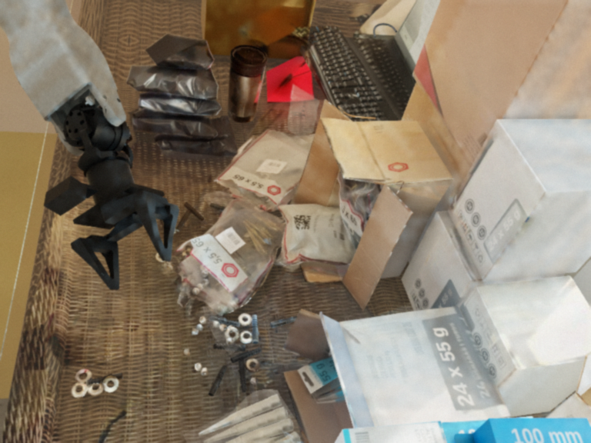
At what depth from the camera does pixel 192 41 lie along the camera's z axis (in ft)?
3.78

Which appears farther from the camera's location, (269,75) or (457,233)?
(269,75)

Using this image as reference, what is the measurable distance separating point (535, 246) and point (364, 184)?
12.45 inches

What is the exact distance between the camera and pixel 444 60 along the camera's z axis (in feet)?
3.05

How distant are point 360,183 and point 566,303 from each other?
1.273 feet

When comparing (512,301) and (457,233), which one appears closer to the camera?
(512,301)

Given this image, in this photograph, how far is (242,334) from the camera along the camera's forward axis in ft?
3.12

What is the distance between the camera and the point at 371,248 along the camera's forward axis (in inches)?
37.06

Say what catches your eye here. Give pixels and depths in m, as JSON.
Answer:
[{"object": "white parts bag", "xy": [312, 238], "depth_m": 1.034}, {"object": "brown carton", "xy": [402, 208], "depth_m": 0.842}]

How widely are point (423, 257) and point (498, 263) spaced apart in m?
0.18

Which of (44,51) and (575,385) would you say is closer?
(44,51)

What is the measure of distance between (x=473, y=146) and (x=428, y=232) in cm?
17.3

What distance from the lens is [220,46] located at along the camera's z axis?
1.47 metres

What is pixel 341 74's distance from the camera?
4.699 feet

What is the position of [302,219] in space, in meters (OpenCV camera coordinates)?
(0.014, -0.004, 1.055)

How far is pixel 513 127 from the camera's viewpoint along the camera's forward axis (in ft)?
2.61

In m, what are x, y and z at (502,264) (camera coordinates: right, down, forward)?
(0.306, 0.063, 0.827)

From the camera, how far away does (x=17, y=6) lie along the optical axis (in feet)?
2.46
